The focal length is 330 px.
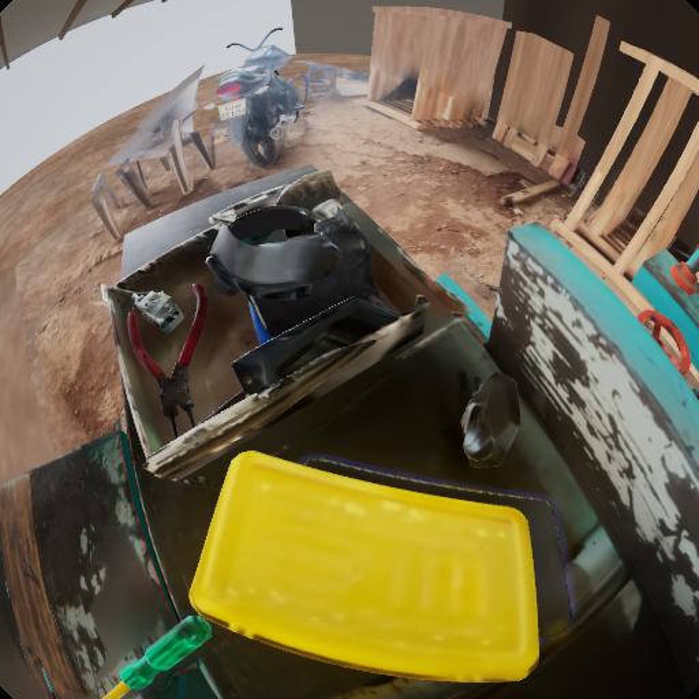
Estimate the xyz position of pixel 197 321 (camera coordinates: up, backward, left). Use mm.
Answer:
(28, -307, 151)

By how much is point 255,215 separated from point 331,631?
0.359 meters

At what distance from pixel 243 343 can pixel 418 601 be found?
0.839 ft

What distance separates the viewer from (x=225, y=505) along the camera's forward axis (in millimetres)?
173

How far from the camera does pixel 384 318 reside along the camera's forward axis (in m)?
0.275

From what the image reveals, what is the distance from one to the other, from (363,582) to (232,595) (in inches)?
2.83

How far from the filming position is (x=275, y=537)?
0.163 metres

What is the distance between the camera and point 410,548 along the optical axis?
15.9 centimetres

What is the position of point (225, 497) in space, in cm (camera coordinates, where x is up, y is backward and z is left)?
(-8.8, -17.7, 7.3)

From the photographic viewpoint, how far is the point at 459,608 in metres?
0.134

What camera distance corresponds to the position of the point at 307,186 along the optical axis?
0.336m

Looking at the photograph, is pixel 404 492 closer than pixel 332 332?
Yes

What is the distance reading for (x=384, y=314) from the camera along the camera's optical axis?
0.902 feet

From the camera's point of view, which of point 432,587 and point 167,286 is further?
point 167,286

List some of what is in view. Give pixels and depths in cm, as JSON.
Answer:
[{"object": "black coiled strap", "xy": [292, 260], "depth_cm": 26.9}, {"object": "yellow plastic box", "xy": [373, 578], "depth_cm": 14.8}, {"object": "green screwdriver", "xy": [157, 662], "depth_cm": 13.3}]

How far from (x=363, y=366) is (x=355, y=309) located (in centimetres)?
5.5

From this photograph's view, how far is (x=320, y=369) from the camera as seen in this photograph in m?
0.237

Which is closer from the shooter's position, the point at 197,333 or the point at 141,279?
the point at 197,333
